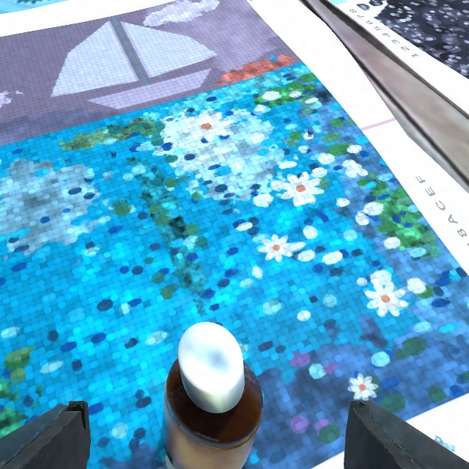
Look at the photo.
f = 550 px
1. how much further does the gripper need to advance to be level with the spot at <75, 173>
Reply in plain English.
The along-axis distance from the fingertips to the spot at <75, 173> works out to 6.6 in.
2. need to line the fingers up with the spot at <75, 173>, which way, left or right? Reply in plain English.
For alignment with the spot at <75, 173>, the direction of travel is left.
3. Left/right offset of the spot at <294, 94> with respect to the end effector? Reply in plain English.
Relative to the jaws, the side-to-side position of the spot at <294, 94> is 1.4 in right.
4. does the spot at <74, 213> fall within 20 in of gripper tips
yes
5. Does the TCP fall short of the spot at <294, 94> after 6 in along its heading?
yes
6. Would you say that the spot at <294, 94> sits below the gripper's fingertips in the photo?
No.
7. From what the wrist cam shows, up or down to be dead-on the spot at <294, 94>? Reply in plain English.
For pointing at the spot at <294, 94>, the required shift in the wrist image is up.
